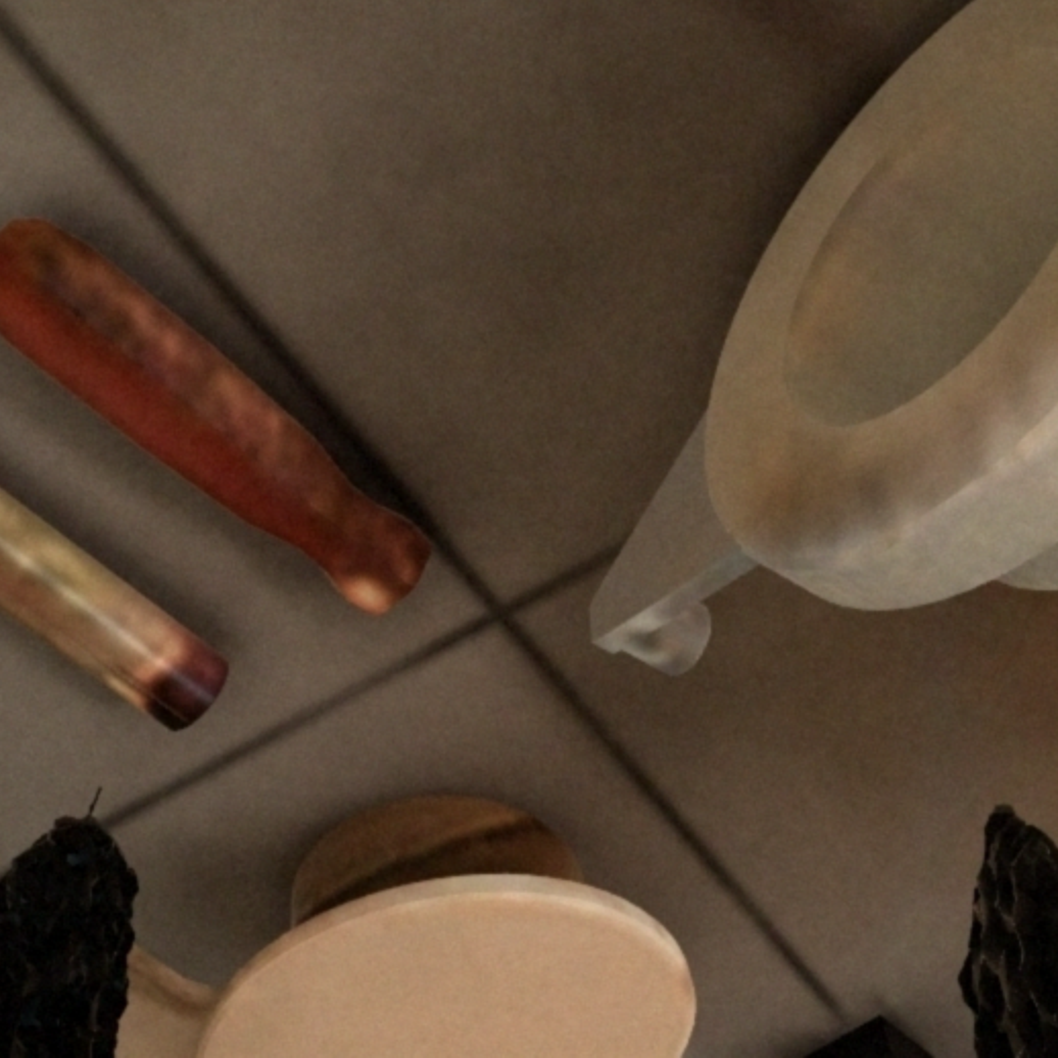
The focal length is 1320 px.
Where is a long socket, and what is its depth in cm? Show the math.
Position in the image: (50, 579)
Edges: (6, 614), (64, 537)
Size in the image = sqrt((64 - 6)^2 + (614 - 537)^2) = 96 px
True size ≈ 1.5 cm
Distance = focal length * true size / size in the image = 1320 * 1.5 / 96 = 20.6 cm
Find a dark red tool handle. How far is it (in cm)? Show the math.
Position in the image: (74, 323)
Edges: (161, 462), (237, 367)
Size in the image = sqrt((237 - 161)^2 + (462 - 367)^2) = 122 px
True size ≈ 1.8 cm
Distance = focal length * true size / size in the image = 1320 * 1.8 / 122 = 19.5 cm
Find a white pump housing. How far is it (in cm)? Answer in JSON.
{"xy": [934, 397], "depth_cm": 13.6}
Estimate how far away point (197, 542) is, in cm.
23.1
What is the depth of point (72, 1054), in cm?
10.4
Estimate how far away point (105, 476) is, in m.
0.223
